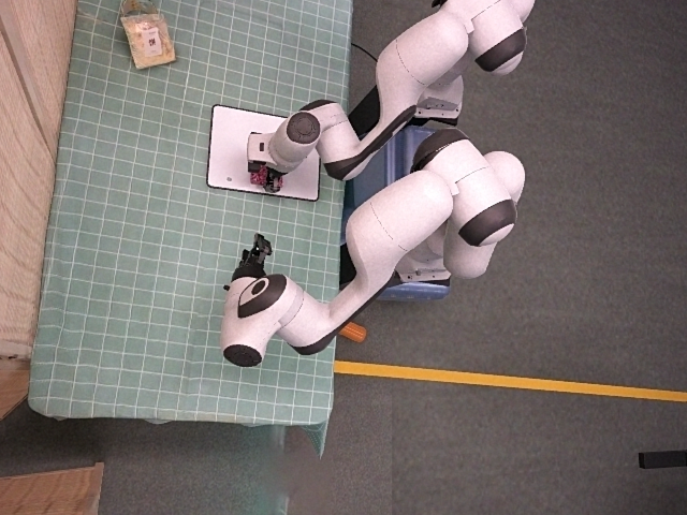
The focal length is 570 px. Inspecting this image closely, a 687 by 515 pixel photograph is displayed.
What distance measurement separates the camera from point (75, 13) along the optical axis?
1457mm

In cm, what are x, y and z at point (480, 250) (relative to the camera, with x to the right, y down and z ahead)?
(29.2, -1.5, 121.1)

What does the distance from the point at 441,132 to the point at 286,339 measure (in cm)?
46.1

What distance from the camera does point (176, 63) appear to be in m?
1.461

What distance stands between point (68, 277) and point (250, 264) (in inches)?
17.34

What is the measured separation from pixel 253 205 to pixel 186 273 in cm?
24.7

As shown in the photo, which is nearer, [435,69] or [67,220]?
[435,69]

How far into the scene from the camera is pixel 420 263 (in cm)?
149.7

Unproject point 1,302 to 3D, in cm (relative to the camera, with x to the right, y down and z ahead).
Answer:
(-60.8, 7.9, 100.8)

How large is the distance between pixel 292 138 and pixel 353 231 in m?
0.341

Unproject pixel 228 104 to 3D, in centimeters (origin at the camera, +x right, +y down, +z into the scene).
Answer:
(-30.4, -40.3, 149.6)

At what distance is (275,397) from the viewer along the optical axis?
4.634 ft

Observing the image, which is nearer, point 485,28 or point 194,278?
point 485,28

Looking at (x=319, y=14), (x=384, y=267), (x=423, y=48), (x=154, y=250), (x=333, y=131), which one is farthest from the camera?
(x=319, y=14)

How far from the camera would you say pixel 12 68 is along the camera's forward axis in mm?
898

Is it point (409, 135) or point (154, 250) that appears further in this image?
point (409, 135)

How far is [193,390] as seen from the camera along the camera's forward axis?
134.8 cm

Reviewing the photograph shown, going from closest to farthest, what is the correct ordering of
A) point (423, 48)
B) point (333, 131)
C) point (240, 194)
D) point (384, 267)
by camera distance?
point (384, 267)
point (423, 48)
point (333, 131)
point (240, 194)

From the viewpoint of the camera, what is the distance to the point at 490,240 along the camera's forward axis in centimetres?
94.3

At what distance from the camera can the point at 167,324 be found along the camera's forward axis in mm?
1352

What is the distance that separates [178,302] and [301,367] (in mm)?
347

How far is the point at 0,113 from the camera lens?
864mm

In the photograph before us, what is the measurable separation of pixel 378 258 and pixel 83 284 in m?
0.752
